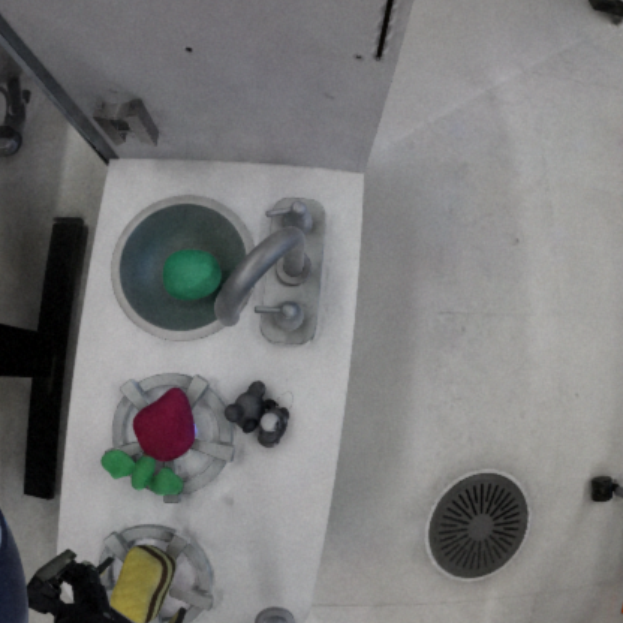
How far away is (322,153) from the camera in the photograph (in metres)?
0.506

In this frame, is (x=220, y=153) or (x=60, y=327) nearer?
(x=220, y=153)

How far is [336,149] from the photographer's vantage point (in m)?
0.493

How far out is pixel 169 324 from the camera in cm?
53.7

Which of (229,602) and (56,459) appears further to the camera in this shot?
(56,459)

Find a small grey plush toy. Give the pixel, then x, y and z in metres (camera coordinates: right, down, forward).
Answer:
(253, 414), at (-0.055, 0.101, 0.473)

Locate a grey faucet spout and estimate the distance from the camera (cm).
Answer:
(261,262), 35.7 cm

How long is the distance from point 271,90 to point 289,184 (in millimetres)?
157

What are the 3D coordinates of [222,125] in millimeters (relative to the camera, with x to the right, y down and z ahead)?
(-82, -184, 454)

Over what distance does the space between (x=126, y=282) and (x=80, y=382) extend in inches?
4.98

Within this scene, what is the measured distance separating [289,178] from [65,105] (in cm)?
25.6

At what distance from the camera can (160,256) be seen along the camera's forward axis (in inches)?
22.52

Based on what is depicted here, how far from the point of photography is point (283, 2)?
10.95 inches

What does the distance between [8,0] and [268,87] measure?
0.220 metres

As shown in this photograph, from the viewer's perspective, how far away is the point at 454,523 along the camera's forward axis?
920 millimetres

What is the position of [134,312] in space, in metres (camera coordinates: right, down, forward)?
(-0.192, 0.000, 0.509)

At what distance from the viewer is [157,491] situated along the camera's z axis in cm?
45.4

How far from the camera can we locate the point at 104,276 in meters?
0.517

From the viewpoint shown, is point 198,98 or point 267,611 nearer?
point 198,98
